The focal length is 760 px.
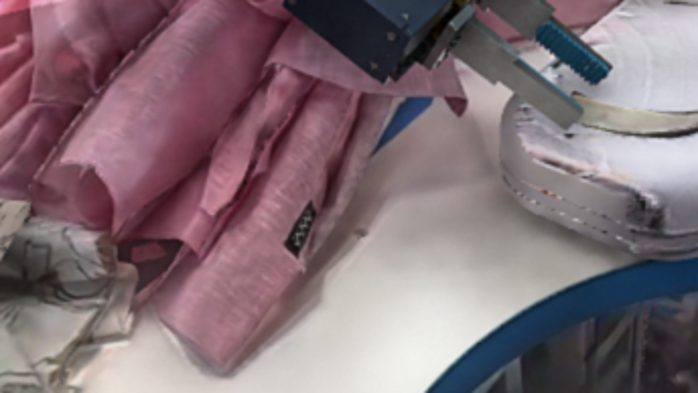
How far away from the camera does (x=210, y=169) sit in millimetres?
505

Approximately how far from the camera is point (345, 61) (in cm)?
51.8

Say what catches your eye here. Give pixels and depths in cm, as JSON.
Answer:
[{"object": "curved beige strip", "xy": [684, 124], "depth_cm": 41.9}]

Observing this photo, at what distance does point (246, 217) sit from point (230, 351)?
0.082 meters

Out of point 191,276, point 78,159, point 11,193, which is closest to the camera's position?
point 78,159

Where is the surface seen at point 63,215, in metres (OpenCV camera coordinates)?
(-0.183, 0.012, 0.507)

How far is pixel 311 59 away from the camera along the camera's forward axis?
1.668 feet

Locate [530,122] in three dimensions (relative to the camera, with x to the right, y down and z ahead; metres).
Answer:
(0.113, -0.046, 0.463)

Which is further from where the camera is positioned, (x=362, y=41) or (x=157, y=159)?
(x=157, y=159)

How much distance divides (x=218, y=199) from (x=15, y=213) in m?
0.132

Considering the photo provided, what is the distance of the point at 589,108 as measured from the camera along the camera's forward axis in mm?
456

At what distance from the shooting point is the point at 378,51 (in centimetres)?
41.0

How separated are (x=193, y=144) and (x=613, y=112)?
0.893 ft

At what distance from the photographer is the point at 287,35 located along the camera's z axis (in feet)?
1.700

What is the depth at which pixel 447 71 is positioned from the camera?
520mm

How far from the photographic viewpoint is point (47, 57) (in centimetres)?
53.5

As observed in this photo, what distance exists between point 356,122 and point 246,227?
0.125 metres

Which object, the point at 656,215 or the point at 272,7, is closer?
the point at 656,215
